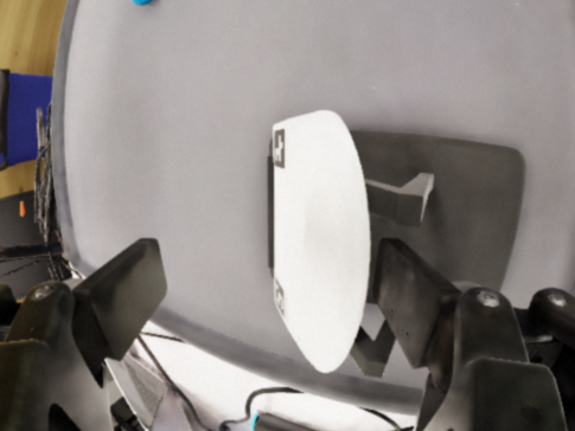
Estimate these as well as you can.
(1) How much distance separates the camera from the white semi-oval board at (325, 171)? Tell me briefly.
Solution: Looks like 3.6 in.
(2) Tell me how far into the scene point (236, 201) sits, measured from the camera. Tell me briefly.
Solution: Close to 7.1 in.
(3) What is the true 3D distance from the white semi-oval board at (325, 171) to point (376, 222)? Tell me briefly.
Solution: Best guess: 2.5 in.
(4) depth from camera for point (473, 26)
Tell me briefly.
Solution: Maybe 3.6 in.
